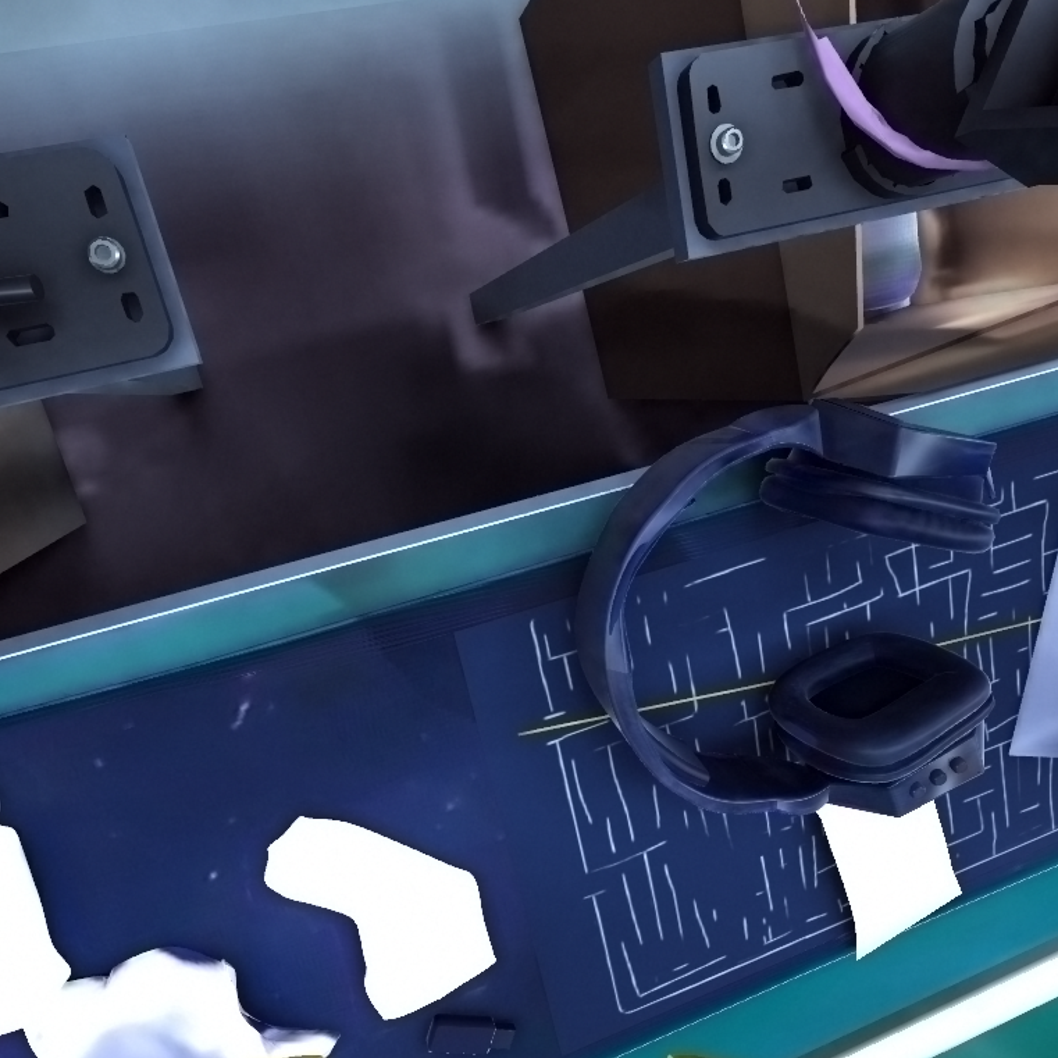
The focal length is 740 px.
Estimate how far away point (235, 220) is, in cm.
94.6
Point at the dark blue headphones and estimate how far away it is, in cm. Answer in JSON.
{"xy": [918, 711], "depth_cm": 32.7}
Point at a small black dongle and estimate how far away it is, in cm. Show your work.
Position in the image: (458, 1026)
Edge pixels: (428, 1032), (512, 1036)
Apparent span = sqrt((512 - 428)^2 + (1036 - 1032)^2) = 84 px
Physical span ≈ 4.7 cm
Distance from the camera = focal length * physical span / apparent span = 740 * 4.7 / 84 = 41.4 cm
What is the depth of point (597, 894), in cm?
39.7
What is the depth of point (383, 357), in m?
1.03
